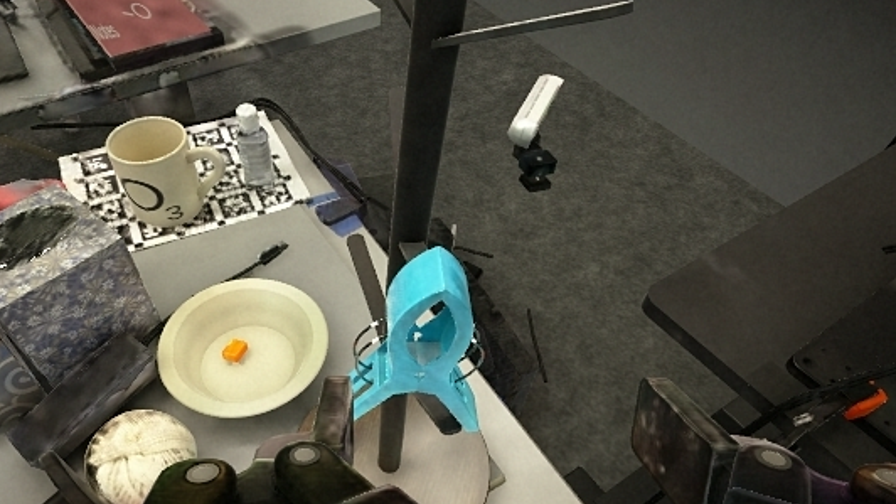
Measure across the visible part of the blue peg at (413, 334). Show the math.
True size ~ 5.1 cm
Opposite edges: (362, 330), (479, 341)
Size in the image = sqrt((479 - 362)**2 + (341 - 330)**2) = 118 px
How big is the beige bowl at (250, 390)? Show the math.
True size ~ 15.5 cm
Opposite edges: (158, 348), (328, 348)
Size in the image = 328 - 158 = 170 px
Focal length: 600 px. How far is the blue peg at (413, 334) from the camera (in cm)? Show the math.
Distance from the camera = focal length * true size / size in the image = 600 * 5.1 / 118 = 25.9 cm
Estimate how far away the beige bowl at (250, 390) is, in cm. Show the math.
Distance from the camera = focal length * true size / size in the image = 600 * 15.5 / 170 = 54.7 cm
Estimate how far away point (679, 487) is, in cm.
13.8
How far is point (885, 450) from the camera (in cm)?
50.6
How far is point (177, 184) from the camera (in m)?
0.672
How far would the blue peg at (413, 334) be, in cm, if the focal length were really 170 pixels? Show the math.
Distance from the camera = focal length * true size / size in the image = 170 * 5.1 / 118 = 7.3 cm
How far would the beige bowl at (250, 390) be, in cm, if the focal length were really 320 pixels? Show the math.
Distance from the camera = focal length * true size / size in the image = 320 * 15.5 / 170 = 29.2 cm
